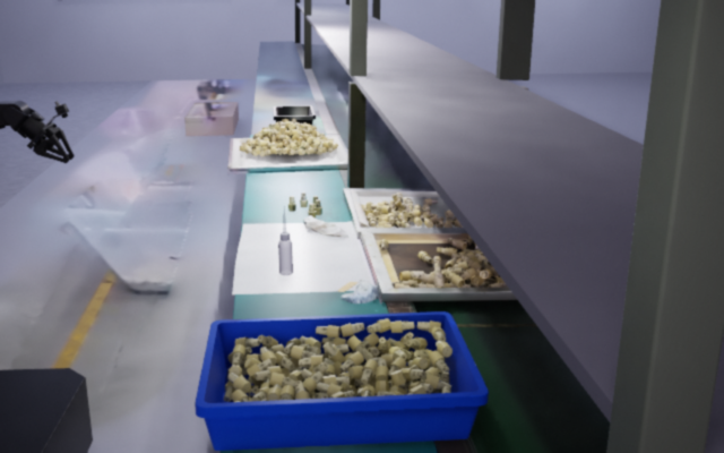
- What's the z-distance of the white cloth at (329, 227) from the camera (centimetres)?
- 215 cm, roughly.
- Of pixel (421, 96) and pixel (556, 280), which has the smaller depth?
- Pixel (556, 280) sits closer.
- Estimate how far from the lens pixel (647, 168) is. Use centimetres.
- Maybe 53 cm.
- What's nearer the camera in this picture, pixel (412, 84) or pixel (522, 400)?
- It's pixel (522, 400).
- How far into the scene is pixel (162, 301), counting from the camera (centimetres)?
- It's roughly 360 cm from the lens.
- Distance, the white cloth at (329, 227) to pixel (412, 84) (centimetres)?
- The distance is about 48 cm.
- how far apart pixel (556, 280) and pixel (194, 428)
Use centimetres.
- I'd say 198 cm.
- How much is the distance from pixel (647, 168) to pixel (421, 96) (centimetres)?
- Around 159 cm, point to point.
